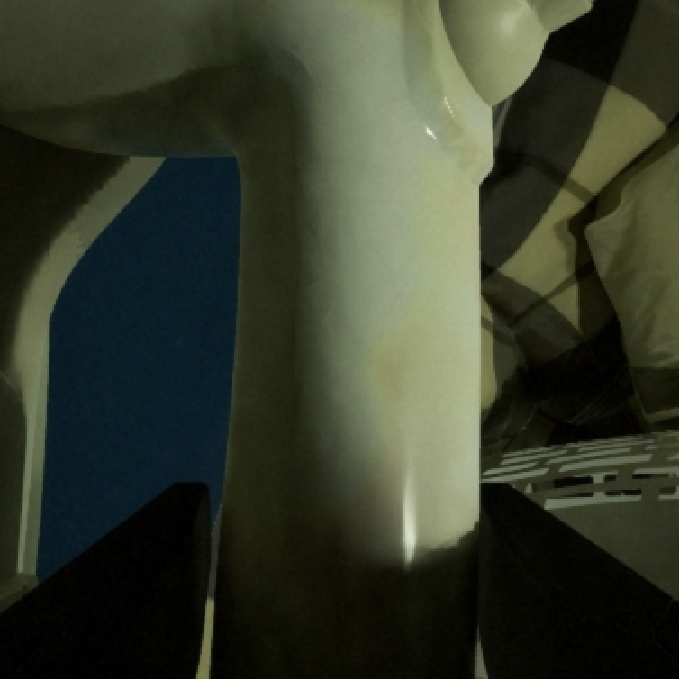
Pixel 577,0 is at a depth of 9.8 centimeters.
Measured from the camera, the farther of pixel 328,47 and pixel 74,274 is pixel 74,274.
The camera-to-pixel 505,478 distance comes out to 87.5 centimeters.
